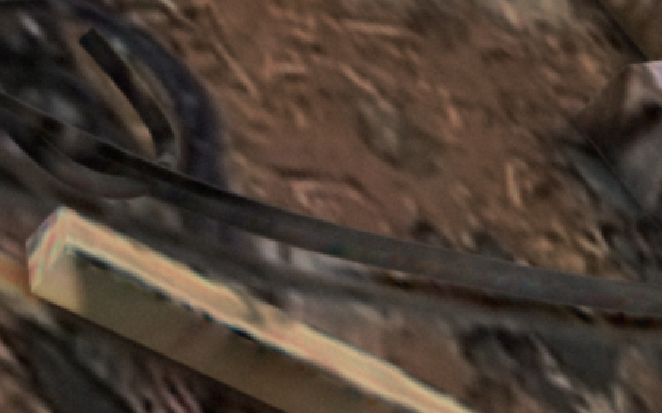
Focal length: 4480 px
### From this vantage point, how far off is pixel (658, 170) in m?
~1.130 m

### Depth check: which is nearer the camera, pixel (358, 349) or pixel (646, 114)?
Pixel (358, 349)

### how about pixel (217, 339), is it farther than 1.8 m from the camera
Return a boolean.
False

